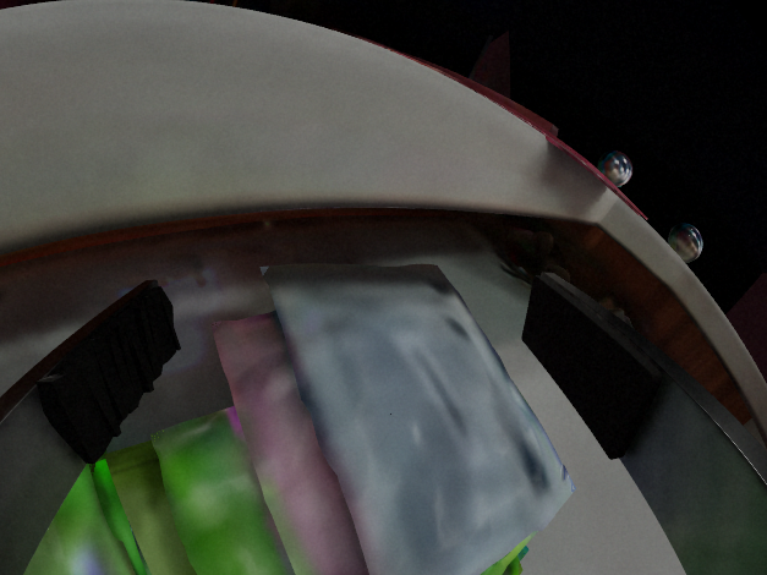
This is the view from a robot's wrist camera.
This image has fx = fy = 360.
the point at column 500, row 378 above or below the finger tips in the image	Below
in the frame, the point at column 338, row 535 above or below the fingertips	Below
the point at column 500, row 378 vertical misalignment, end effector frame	Down 4 centimetres
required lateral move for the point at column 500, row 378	Right
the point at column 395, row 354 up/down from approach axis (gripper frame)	Down 2 centimetres
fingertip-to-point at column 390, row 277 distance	6 centimetres
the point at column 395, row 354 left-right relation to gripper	Right
